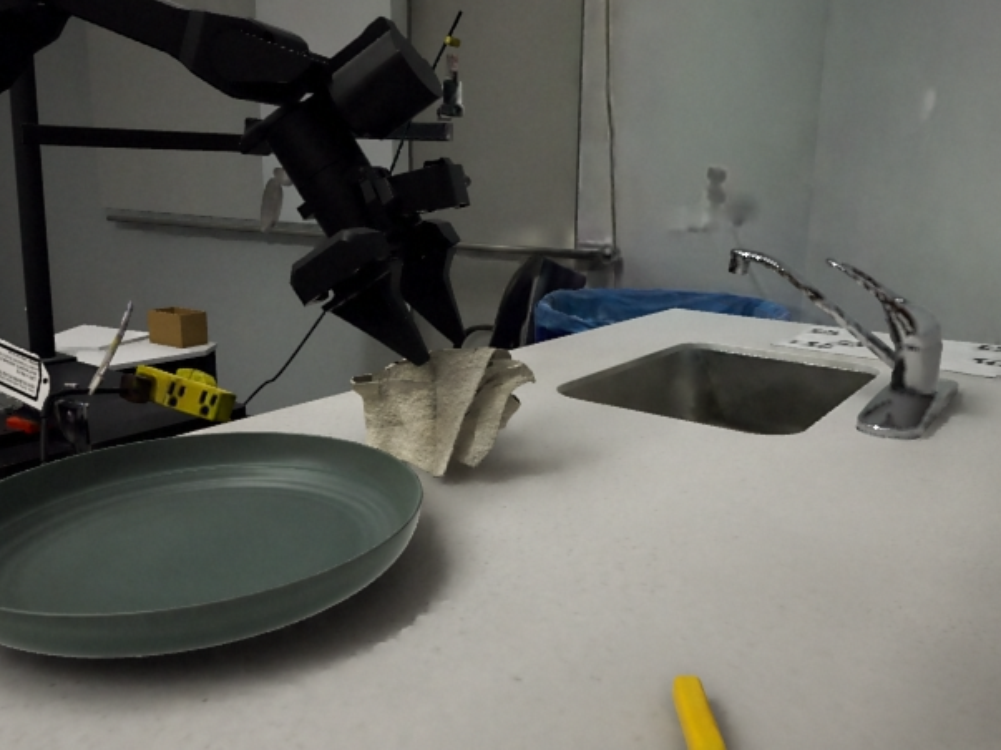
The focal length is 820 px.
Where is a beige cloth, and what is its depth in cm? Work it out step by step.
Location: (445, 399)
Edges: (433, 350), (464, 464)
Size in the image = √((464 - 433)² + (464 - 350)²) = 118 px
True size ≈ 9.1 cm
Depth = focal length × true size / size in the image = 820 × 9.1 / 118 = 63.2 cm
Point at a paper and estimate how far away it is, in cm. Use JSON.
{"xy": [996, 362], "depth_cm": 106.1}
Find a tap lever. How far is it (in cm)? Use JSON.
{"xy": [915, 332], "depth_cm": 80.1}
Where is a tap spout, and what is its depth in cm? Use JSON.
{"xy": [903, 375], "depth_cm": 81.6}
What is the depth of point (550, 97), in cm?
222.2
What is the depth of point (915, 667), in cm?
38.3
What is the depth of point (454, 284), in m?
2.515
